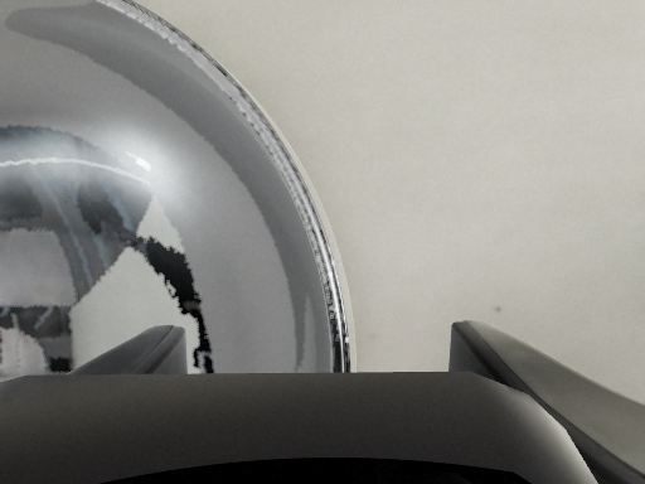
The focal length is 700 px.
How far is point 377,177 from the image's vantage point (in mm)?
172

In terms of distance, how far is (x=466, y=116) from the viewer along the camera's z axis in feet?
0.55

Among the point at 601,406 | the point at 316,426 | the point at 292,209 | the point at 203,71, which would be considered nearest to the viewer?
the point at 316,426

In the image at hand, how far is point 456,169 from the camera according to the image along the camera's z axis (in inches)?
6.63

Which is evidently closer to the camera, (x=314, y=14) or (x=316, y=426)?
(x=316, y=426)

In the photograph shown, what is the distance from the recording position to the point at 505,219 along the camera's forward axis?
166mm

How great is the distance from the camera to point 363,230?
172mm

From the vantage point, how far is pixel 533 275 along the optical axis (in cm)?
16.5

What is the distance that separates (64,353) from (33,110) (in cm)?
6.1

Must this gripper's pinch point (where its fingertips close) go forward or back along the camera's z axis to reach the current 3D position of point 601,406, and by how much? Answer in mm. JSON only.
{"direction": "back", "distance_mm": 46}

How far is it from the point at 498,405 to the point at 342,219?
0.504 feet

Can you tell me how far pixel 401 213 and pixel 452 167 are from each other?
1.7 centimetres

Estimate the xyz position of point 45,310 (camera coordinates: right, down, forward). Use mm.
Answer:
(-70, 17, 179)

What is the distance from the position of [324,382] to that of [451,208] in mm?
151

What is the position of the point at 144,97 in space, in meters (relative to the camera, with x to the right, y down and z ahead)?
(-0.038, -0.031, 0.150)

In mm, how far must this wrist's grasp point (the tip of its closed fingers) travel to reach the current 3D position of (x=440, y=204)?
69

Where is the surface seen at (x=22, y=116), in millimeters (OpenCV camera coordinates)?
(-69, -29, 161)

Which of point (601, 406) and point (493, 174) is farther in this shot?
point (493, 174)

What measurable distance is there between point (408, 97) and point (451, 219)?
0.03 metres

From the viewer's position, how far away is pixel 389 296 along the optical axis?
0.17m

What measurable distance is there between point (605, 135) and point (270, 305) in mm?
86

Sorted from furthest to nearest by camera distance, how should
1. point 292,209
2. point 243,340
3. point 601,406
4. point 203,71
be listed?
point 243,340
point 292,209
point 203,71
point 601,406

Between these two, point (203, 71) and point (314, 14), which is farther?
point (314, 14)

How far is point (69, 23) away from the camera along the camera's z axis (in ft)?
0.43

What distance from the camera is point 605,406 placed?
0.222ft

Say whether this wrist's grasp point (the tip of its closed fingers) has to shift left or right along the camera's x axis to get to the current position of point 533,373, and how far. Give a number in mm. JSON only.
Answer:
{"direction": "right", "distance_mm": 24}

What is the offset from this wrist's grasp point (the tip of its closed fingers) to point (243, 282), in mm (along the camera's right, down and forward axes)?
(-17, -11, 47)
